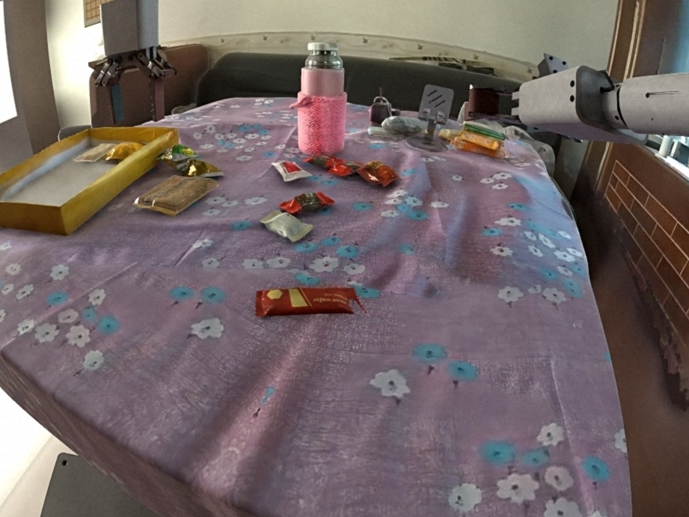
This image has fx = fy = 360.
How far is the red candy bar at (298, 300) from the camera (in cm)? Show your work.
Real size ≈ 8.3 cm
Opposite edges: (256, 302), (358, 299)
Size in the image = √((358 − 256)² + (302 − 299)²) = 102 px
Depth = focal length × real size / size in the image = 360 × 8.3 / 102 = 29.3 cm
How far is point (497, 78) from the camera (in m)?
1.442
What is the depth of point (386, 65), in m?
1.531
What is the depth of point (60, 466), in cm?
46.3
